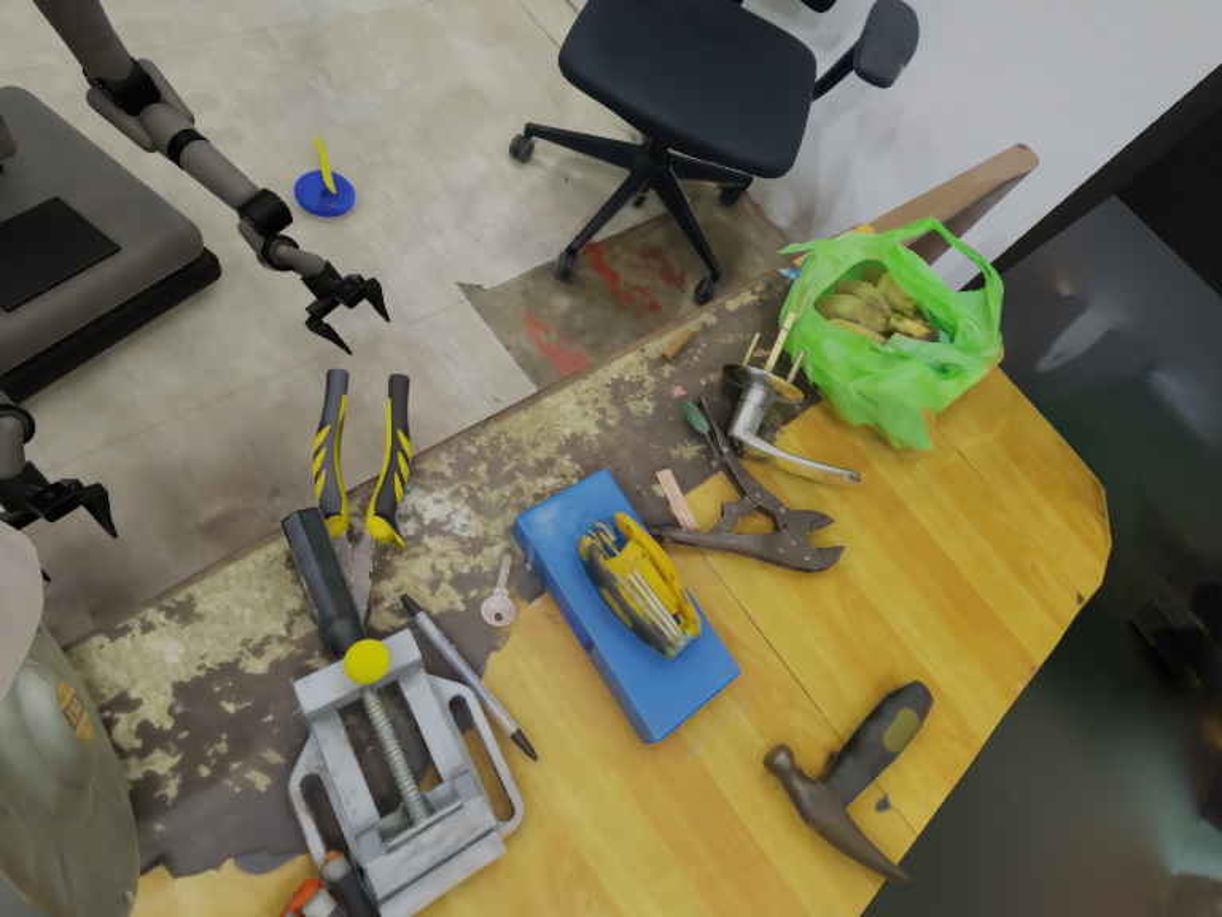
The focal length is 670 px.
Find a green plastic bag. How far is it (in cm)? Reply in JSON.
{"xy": [877, 390], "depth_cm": 55.3}
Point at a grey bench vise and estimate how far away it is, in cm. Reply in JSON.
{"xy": [385, 862], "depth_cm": 34.7}
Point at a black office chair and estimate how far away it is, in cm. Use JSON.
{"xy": [672, 53], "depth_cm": 131.8}
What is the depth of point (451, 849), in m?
0.358
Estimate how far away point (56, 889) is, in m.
0.239
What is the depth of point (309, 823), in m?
0.372
